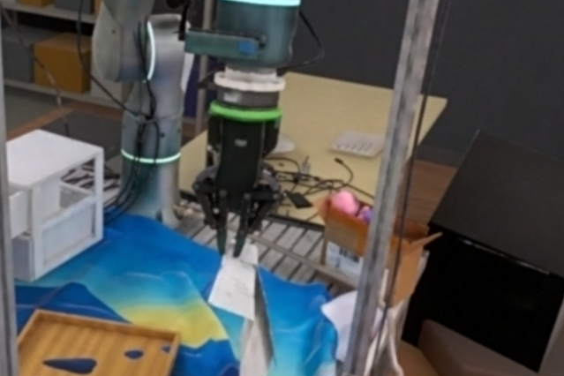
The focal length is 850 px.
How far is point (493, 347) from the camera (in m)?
2.634
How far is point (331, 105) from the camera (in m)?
2.748
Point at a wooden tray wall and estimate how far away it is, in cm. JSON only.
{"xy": [169, 364], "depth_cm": 137.0}
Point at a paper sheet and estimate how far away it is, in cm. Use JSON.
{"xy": [244, 273], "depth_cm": 114.5}
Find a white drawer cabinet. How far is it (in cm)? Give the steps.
Location: (34, 149)
Endpoints: (53, 134), (61, 263)
Size in the image = sqrt((61 - 53)^2 + (263 - 134)^2) = 129 px
Physical size ≈ 26.9 cm
Depth = focal length * physical size / size in the image = 850 * 26.9 / 129 = 177.2 cm
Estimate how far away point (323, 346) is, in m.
1.400
